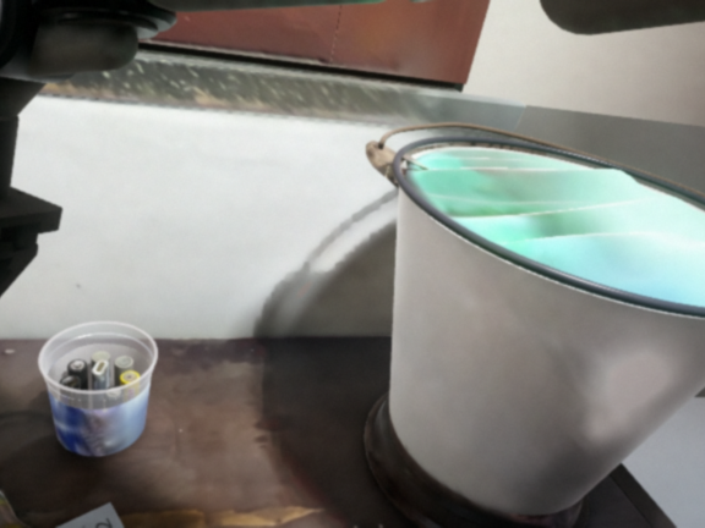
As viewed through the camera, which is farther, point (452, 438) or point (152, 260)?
point (152, 260)

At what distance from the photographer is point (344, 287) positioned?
0.58m

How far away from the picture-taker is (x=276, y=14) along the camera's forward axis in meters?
0.43

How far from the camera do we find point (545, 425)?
1.109 ft

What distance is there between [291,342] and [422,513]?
0.725ft

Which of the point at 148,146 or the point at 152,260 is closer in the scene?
the point at 148,146

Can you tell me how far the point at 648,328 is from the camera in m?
0.28

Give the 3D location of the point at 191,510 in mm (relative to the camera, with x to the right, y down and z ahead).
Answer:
(-113, 173, 391)

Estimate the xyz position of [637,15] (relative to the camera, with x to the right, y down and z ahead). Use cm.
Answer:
(7.1, -6.3, 14.8)

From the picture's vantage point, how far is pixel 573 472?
14.47 inches

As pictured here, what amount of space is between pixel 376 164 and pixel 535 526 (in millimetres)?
282

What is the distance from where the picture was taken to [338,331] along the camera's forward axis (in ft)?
1.99

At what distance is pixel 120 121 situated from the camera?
432 millimetres

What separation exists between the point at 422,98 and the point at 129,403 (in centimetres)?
34.0

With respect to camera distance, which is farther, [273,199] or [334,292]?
[334,292]

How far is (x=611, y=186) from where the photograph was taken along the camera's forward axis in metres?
0.43

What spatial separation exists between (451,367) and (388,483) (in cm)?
14.2
